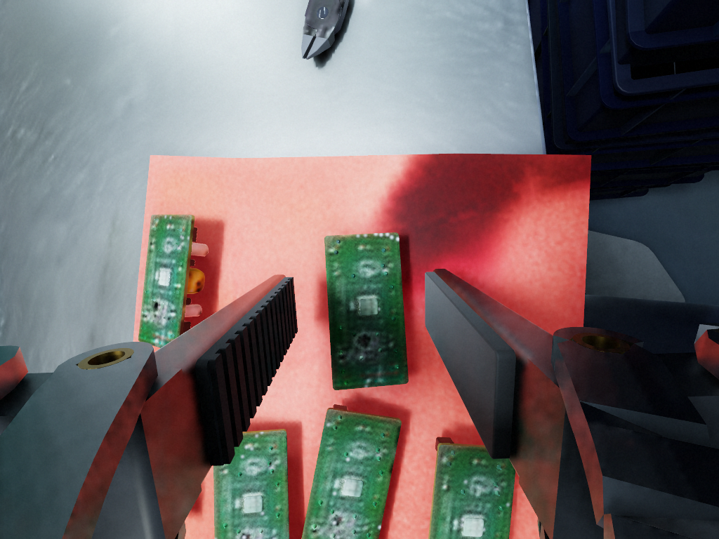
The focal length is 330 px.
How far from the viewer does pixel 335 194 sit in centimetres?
14.0

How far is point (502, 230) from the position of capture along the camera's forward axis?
12.7 cm

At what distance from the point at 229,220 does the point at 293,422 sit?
0.09 m

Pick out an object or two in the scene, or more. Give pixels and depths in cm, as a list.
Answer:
- cutting pliers [323, 22]: 13.9 cm
- green circuit board [359, 281]: 12.2 cm

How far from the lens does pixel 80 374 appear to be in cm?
3.9

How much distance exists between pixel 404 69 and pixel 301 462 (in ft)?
0.57

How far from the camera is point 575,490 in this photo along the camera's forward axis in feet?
0.13

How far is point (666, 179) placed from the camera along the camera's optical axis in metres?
0.59

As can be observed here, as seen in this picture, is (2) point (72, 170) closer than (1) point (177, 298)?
No

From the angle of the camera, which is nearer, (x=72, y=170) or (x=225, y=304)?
(x=225, y=304)

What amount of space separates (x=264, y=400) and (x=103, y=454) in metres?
0.12

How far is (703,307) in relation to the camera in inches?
13.39

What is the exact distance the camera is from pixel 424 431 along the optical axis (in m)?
0.13

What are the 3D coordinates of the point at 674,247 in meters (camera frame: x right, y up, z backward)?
(0.729, 0.051, -0.752)

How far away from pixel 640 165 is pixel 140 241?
631 mm

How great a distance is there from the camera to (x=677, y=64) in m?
0.63

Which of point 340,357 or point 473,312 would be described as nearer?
point 473,312

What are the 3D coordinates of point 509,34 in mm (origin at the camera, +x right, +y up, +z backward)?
(61, 95, -131)
